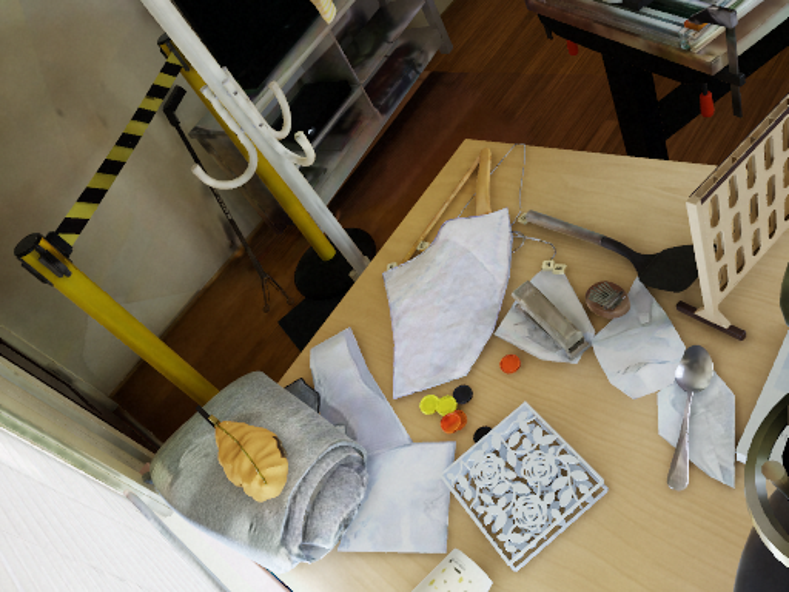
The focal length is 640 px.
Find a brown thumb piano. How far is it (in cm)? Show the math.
Pixel: (615, 302)
Edge pixels: (592, 285), (623, 315)
Size in pixels = √((623 - 592)² + (315 - 285)²) = 43 px
Real size ≈ 6.6 cm
Distance = focal length × real size / size in pixels = 640 × 6.6 / 43 = 98.2 cm
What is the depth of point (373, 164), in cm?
284.2
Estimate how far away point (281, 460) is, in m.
0.918
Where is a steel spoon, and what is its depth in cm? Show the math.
Pixel: (692, 363)
Edge pixels: (668, 486), (701, 345)
Size in pixels = √((701 - 668)² + (486 - 345)²) = 145 px
Real size ≈ 19.3 cm
Distance = focal length × real size / size in pixels = 640 × 19.3 / 145 = 85.2 cm
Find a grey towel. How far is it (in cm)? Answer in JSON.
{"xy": [319, 457], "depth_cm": 92.6}
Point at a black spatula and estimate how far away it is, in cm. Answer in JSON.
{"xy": [674, 278], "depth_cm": 90.4}
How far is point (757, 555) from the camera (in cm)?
24.7
